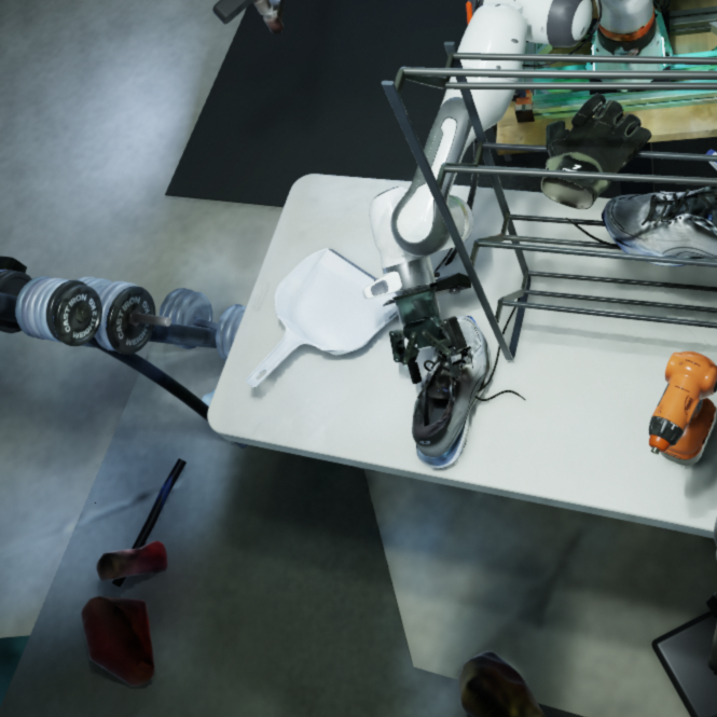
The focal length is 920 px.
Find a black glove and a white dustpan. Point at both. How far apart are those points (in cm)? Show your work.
Black glove: at (584, 146), depth ≈ 130.4 cm
White dustpan: at (331, 295), depth ≈ 186.9 cm
Offset across the image ≈ 45.6 cm
Depth offset = 186.9 − 130.4 = 56.5 cm
Straight-line distance = √(offset across the image² + depth offset²) = √(45.6² + 56.5²) = 72.6 cm
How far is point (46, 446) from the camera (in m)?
2.96
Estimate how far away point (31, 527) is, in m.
2.84
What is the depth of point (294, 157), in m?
3.20
